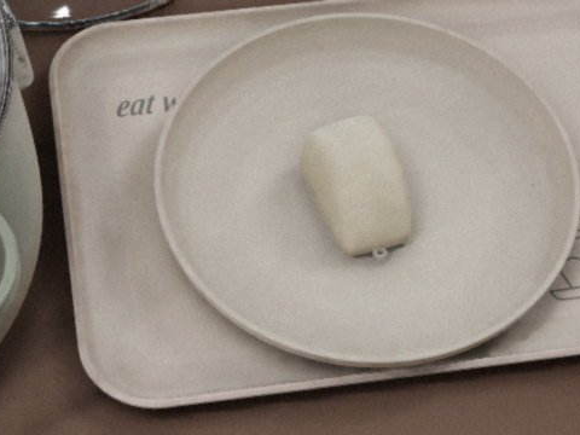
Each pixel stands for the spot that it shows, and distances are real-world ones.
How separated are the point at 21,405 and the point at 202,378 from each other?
81 mm

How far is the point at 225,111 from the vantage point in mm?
848

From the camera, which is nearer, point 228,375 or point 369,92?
point 228,375

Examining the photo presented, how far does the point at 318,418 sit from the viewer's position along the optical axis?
77.2cm

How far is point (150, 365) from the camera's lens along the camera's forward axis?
0.780 meters

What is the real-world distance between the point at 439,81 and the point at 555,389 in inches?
6.76

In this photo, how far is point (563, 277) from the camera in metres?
0.815

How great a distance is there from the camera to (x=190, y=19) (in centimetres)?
88.0

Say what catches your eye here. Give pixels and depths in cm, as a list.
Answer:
- white rounded block (369, 213): 79.1 cm
- white plate (233, 178): 83.3 cm

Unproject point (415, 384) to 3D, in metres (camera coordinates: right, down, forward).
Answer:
(0.056, 0.075, 0.784)

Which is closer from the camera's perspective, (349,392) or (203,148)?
(349,392)

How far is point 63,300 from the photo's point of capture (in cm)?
80.2

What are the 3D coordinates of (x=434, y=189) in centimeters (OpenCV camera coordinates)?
(6.9, -1.4, 83.4)

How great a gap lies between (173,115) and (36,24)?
0.110 meters

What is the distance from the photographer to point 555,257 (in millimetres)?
794

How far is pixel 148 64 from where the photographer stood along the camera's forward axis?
0.877 m

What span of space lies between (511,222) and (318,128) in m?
0.106
